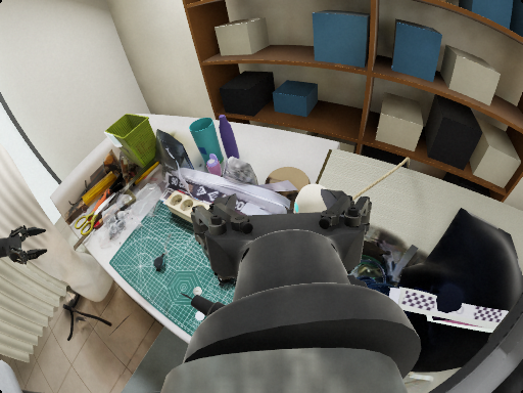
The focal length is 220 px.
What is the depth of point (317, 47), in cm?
89.2
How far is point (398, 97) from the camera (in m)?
1.079
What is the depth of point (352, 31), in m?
0.745
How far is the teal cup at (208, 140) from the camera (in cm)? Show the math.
Actual size ≈ 6.8 cm
Endpoints: (196, 144), (217, 138)
Size in pixels = √((217 − 196)² + (144 − 138)²) = 22 px
Distance from the camera = focal length × actual size ÷ size in pixels = 220 × 6.8 ÷ 22 = 68.0 cm
